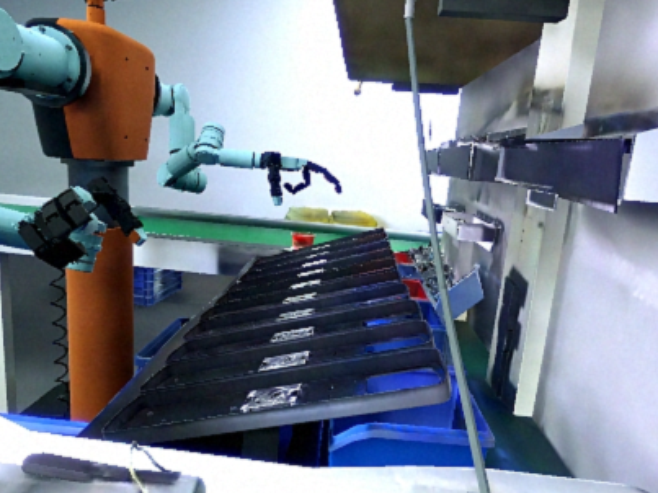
The long black tray near (x=417, y=328) and pixel (x=551, y=206): which is further from the camera?
=> the long black tray near (x=417, y=328)
Pixel (x=502, y=350) and the grey cord near (x=446, y=309): which is further from the camera?
=> pixel (x=502, y=350)
Pixel (x=301, y=294) and pixel (x=196, y=376): which is further from the camera?
=> pixel (x=301, y=294)
Pixel (x=121, y=240) and pixel (x=394, y=384): which is further from the camera?
=> pixel (x=121, y=240)
How far would I have to move to get from the long black tray near (x=417, y=328) to the grey cord near (x=446, y=309) in a straight line? (in millimetres)
=> 211 millimetres
Along the viewing direction, how far away is pixel (x=183, y=180)? (in millimetres)
=> 1336 millimetres
Distance between pixel (x=196, y=376) and pixel (x=301, y=294) please
(in millimetres)
=> 256 millimetres
